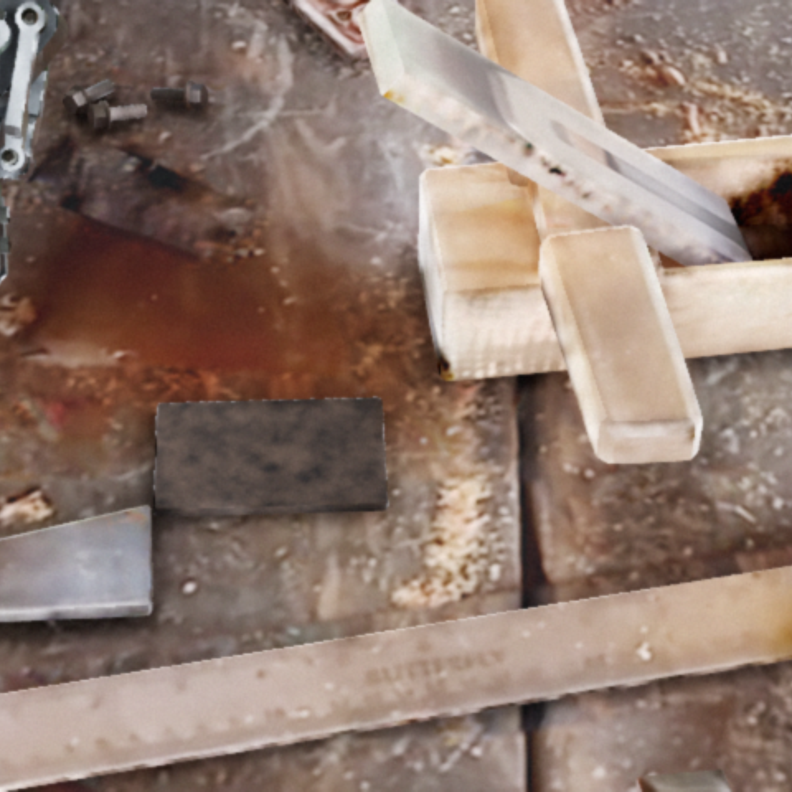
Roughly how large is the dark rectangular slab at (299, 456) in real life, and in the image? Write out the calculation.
True size ≈ 8.2 cm
Opposite edges: (155, 460), (385, 454)
Apparent size = √((385 − 155)² + (460 − 454)²) = 230 px
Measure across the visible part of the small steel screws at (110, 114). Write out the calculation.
True size ≈ 2.0 cm
Opposite edges: (87, 112), (135, 118)
Apparent size = √((135 − 87)² + (118 − 112)²) = 48 px
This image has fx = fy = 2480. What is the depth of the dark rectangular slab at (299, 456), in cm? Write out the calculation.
Distance from the camera = focal length × true size ÷ apparent size = 2480 × 8.2 ÷ 230 = 88.4 cm
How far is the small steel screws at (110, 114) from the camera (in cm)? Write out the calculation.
Distance from the camera = focal length × true size ÷ apparent size = 2480 × 2.0 ÷ 48 = 103.3 cm
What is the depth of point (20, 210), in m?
0.983
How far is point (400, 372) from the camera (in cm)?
91.7
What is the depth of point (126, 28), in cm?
106.3
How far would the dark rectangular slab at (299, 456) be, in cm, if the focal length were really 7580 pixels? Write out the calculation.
Distance from the camera = focal length × true size ÷ apparent size = 7580 × 8.2 ÷ 230 = 270.2 cm
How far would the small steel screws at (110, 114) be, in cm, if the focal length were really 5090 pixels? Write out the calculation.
Distance from the camera = focal length × true size ÷ apparent size = 5090 × 2.0 ÷ 48 = 212.1 cm
